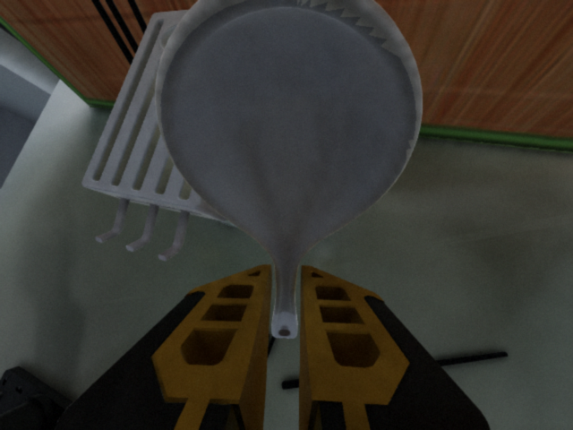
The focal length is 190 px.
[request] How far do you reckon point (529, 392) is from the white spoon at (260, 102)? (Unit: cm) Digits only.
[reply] 34.9
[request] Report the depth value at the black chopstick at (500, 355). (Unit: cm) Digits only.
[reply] 19.6
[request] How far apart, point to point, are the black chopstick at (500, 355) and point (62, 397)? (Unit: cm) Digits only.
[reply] 56.9
